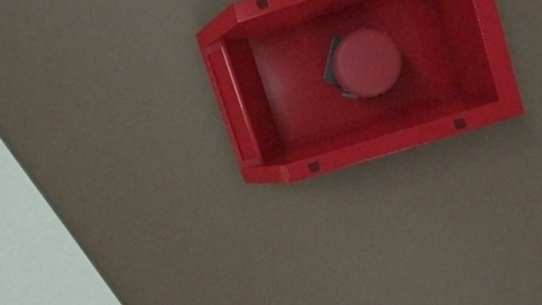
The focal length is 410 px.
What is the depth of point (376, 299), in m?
0.33
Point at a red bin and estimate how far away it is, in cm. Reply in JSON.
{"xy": [448, 21], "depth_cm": 27.9}
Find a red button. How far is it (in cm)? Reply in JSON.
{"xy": [359, 68], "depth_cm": 23.9}
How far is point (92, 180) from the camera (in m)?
0.34
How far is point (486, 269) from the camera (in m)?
0.32
